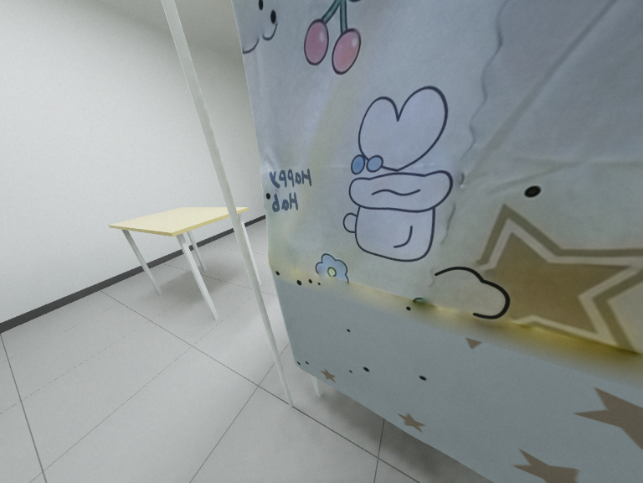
The point at 581,51 — depth?
[A] 83 mm
[B] 179 mm
[C] 388 mm
[D] 839 mm
B
Let me know the depth of the point at 455,47.
[A] 214 mm
[B] 126 mm
A
Please tell me whether the point at 403,306 or the point at 406,67 is farther from the camera.
[A] the point at 406,67
[B] the point at 403,306
B
What's the depth to the point at 339,224?
[A] 398 mm
[B] 212 mm
A
Give the depth of the point at 573,412 relative to the camera.
[A] 460 mm
[B] 309 mm
B
If I'm looking through this camera, how far away is the point at 519,411?
[A] 356 mm
[B] 613 mm
A
